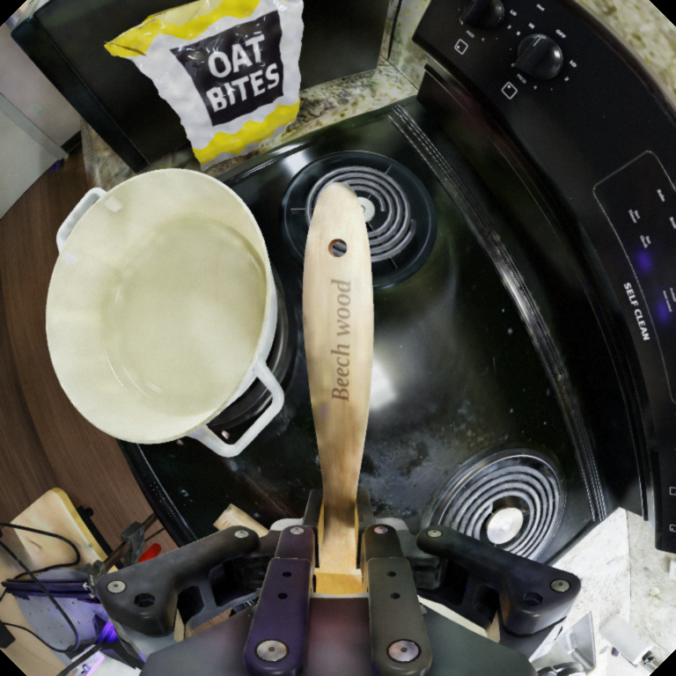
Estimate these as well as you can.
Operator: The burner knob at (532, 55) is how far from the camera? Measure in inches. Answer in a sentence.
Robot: From where the picture was taken, the burner knob at (532, 55) is about 5.7 in away.
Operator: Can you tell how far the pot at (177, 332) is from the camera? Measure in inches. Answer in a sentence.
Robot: The pot at (177, 332) sits 12.2 in from the camera.
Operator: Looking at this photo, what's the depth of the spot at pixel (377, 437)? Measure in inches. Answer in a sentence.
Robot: The camera sees the spot at pixel (377, 437) at a depth of 13.6 in.
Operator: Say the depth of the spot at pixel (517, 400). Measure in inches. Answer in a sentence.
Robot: From where the picture was taken, the spot at pixel (517, 400) is about 14.0 in away.
